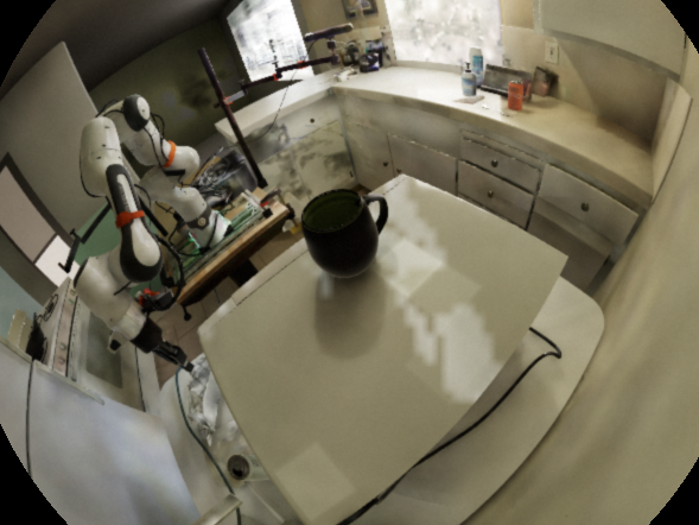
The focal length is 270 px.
From where the picture was taken, the white microwave @ (300, 359) is about 347 mm away.
Relative to the camera, the white checked cloth @ (204, 410) sits at a depth of 558 mm.
Looking through the camera, the black mug @ (341, 229) is about 330 mm away.
